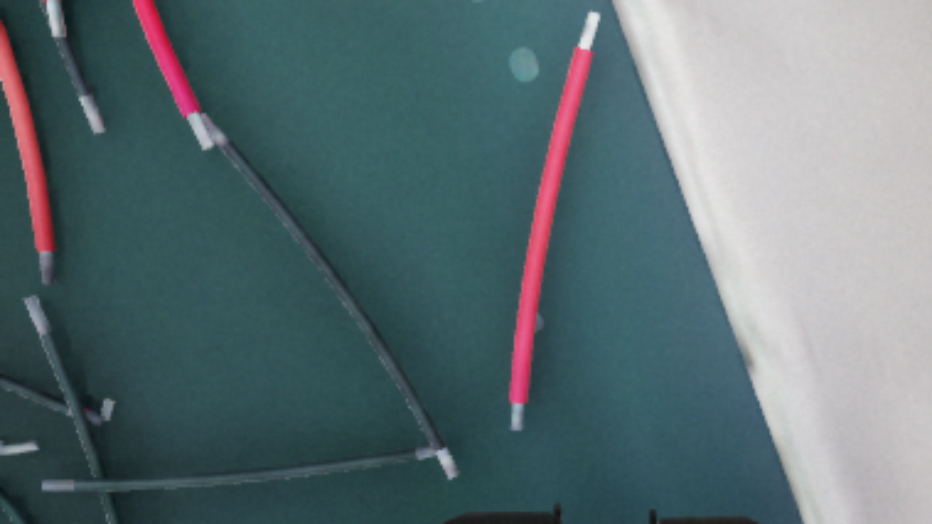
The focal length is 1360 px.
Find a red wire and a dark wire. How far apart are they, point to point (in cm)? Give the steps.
Red wire: pixel (525, 345), depth ≈ 16.5 cm
Dark wire: pixel (109, 503), depth ≈ 16.4 cm
Gap in the image plane ≈ 5.4 cm
Depth gap = 16.5 - 16.4 = 0.1 cm
Total distance = sqrt(gap in the image plane^2 + depth gap^2) = sqrt(5.4^2 + 0.1^2) = 5.4 cm
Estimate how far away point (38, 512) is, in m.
0.168
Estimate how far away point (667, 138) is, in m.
0.173
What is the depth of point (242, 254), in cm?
16.4
